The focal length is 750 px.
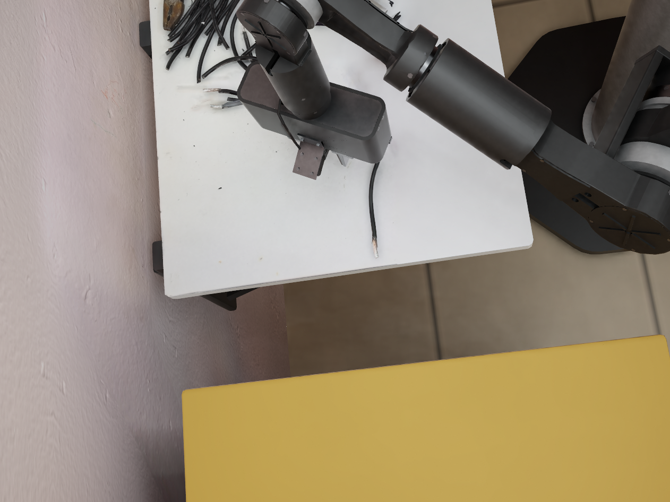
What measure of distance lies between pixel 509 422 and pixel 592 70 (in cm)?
112.5

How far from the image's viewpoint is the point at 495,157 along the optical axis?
614 mm

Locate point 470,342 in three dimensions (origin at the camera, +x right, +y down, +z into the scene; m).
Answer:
(0.278, 0.187, 1.549)

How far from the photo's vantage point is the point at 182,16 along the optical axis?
3.236 feet

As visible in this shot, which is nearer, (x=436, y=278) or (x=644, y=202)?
(x=644, y=202)

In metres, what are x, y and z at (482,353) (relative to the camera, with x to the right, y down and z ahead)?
(0.302, 0.209, 1.539)

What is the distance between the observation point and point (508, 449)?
2.275 feet

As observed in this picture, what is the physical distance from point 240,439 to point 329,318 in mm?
879

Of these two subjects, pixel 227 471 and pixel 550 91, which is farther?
pixel 550 91

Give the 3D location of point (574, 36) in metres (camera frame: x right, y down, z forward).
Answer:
(0.519, -0.464, 1.630)

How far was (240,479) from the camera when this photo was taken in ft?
2.403

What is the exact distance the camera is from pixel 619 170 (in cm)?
61.1

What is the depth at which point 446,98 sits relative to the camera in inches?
23.16

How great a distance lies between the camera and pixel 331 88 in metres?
0.726

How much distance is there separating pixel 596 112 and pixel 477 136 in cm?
99.4

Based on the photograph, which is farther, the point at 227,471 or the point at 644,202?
the point at 227,471

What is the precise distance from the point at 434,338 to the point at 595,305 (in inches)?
12.99

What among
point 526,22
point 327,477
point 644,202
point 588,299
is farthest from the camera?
point 526,22

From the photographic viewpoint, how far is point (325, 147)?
2.576 feet

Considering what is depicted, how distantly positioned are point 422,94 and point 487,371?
0.278 m

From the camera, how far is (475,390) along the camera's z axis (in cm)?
71.2

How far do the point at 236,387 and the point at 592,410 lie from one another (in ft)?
1.118

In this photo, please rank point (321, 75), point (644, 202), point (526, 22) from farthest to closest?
1. point (526, 22)
2. point (321, 75)
3. point (644, 202)
